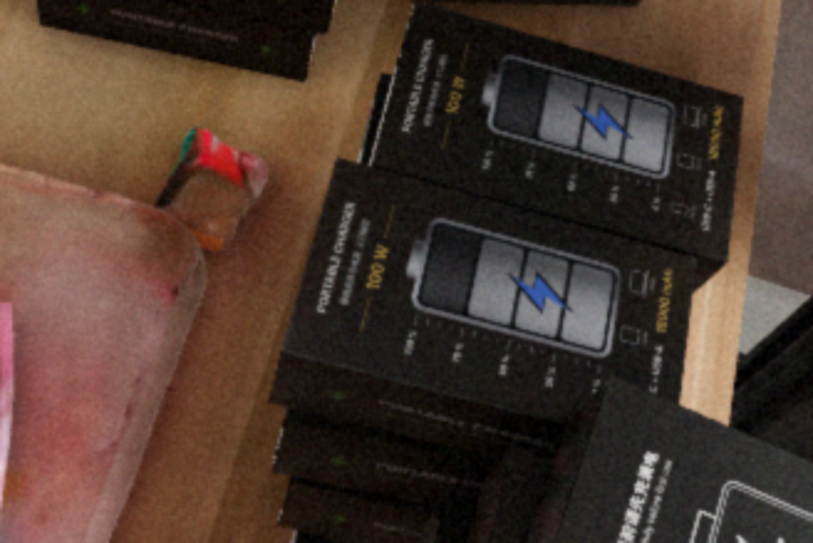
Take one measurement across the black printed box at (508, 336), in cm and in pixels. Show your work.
Actual size ~ 17.8 cm
Edge pixels: (302, 279), (681, 385)
Size in the image = sqrt((681 - 302)**2 + (385 - 279)**2) = 394 px
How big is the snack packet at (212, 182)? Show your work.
Actual size ~ 6.1 cm
Edge pixels: (189, 230), (231, 146)
Size in the image = sqrt((231 - 189)**2 + (230 - 146)**2) = 94 px
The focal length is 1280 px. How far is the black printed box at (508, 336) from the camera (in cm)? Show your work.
Depth = focal length * actual size / size in the image = 1280 * 17.8 / 394 = 57.8 cm
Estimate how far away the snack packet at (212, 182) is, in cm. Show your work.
Depth = focal length * actual size / size in the image = 1280 * 6.1 / 94 = 83.1 cm
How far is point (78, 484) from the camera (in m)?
0.681
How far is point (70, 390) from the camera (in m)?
0.708
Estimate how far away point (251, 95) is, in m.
0.881
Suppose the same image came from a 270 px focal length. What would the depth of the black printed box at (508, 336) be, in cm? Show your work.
Depth = focal length * actual size / size in the image = 270 * 17.8 / 394 = 12.2 cm
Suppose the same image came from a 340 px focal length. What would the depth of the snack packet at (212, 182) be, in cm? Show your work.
Depth = focal length * actual size / size in the image = 340 * 6.1 / 94 = 22.1 cm
